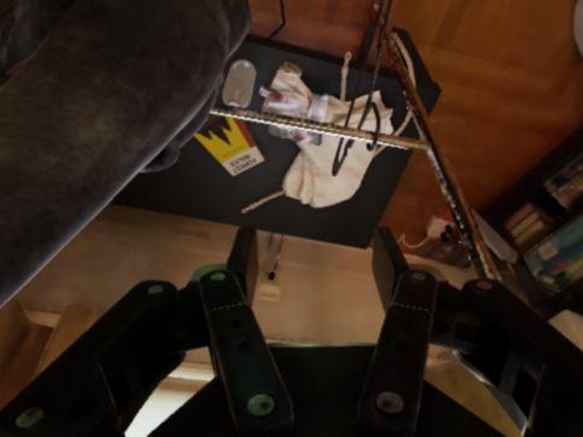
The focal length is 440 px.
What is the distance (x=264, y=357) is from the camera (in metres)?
0.10

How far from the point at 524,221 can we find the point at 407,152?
0.88 metres

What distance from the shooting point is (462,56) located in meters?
1.44

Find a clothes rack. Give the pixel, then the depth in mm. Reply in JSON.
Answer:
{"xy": [468, 223], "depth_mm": 530}

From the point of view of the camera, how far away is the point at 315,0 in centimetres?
134.7

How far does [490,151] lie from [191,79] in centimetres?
157.2

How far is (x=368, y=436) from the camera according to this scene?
0.09 m

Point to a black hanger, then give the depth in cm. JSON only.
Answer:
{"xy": [368, 106], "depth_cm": 72.9}

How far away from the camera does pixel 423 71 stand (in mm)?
1141

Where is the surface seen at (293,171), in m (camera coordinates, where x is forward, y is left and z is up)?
(1.189, -0.006, 0.127)

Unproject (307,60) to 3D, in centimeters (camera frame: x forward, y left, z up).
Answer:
(101.3, -3.9, 36.8)

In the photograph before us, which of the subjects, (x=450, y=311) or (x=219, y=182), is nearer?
(x=450, y=311)

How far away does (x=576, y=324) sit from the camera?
1394 mm

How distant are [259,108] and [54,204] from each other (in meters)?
0.91

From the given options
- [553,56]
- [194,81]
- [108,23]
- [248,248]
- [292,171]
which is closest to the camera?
[248,248]

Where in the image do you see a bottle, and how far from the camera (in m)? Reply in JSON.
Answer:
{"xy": [237, 79], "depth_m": 0.918}

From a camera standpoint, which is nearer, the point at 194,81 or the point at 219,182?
the point at 194,81

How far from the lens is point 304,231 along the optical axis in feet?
4.46

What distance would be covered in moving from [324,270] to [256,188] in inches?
27.85

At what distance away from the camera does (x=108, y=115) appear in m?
0.28
